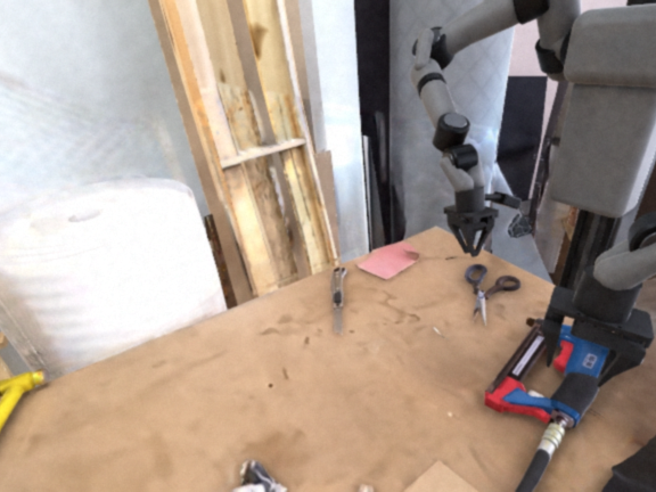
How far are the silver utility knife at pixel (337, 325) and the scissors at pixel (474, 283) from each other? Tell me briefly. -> 30 centimeters
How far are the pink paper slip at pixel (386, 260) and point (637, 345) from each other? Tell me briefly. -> 52 centimeters
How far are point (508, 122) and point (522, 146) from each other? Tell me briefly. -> 13 centimeters
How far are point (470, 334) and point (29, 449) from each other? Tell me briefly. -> 71 centimeters
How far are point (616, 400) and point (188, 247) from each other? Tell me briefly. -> 81 centimeters
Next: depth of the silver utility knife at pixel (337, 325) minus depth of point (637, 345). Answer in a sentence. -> I'd say 29 centimeters.
